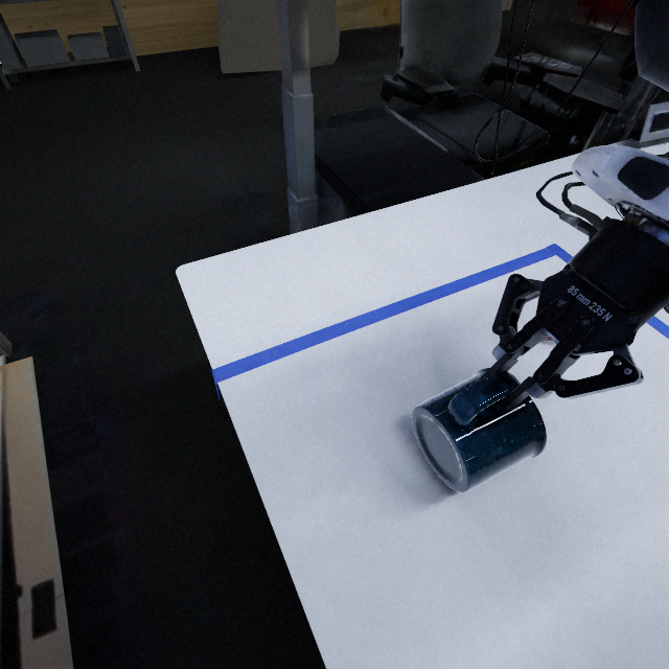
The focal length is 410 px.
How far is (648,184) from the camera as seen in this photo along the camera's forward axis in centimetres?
27.7

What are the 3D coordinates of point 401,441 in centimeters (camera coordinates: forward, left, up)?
(48.2, -8.0, -12.7)

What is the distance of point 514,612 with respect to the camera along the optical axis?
373 mm

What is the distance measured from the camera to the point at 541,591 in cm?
38.4

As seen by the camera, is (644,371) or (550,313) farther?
(644,371)

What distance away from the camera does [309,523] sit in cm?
42.1

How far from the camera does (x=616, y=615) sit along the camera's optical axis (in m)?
0.372

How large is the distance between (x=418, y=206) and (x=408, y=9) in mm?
1064

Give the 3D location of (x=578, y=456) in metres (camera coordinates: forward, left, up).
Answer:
(0.472, -0.283, -0.141)

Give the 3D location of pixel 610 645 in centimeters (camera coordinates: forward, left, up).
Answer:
(35.7, -24.3, -27.3)

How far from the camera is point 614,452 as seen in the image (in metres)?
0.476

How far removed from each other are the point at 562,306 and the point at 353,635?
339 mm

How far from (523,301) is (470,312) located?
236 mm

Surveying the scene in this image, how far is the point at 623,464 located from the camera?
0.466 meters

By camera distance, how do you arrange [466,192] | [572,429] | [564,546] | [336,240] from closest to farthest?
[564,546]
[572,429]
[336,240]
[466,192]

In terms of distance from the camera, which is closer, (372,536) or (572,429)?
(372,536)

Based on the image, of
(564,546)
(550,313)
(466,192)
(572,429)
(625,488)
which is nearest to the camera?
(550,313)

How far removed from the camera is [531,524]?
1.387 feet

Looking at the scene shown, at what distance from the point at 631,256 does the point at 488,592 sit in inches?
12.58

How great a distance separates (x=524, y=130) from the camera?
1.585 m

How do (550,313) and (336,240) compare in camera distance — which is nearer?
(550,313)

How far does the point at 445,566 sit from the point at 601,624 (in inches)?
5.53

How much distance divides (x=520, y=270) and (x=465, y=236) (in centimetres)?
11.8
